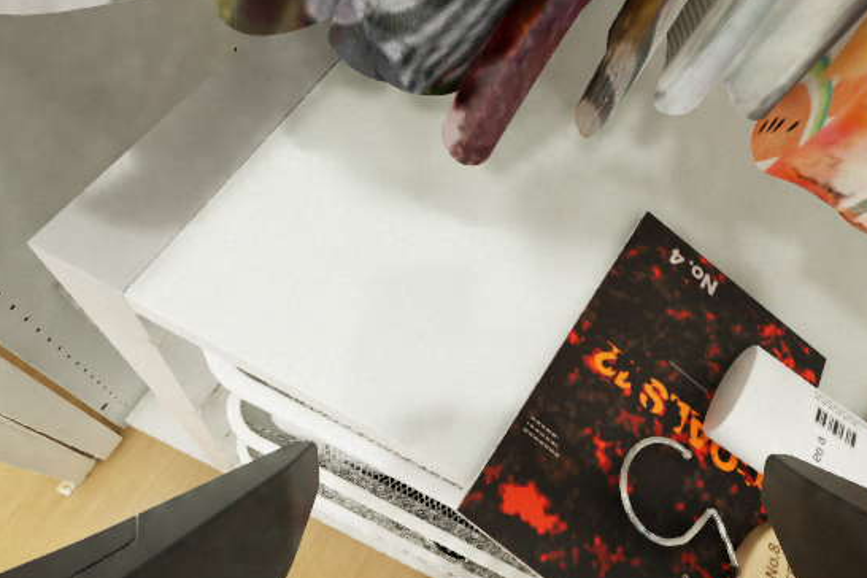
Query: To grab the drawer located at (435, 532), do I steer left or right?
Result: left
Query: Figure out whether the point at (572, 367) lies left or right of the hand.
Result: right
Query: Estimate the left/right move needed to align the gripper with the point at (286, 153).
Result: left 4.4 inches
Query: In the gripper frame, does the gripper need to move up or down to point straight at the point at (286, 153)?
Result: up
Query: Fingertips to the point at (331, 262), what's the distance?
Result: roughly 6.8 inches
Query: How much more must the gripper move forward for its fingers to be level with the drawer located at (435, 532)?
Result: roughly 12.2 inches
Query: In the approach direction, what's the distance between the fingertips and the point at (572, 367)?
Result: roughly 6.2 inches
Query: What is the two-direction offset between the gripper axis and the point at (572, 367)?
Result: right 1.0 inches / down 1.5 inches
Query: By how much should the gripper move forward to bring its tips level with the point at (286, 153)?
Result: roughly 6.9 inches
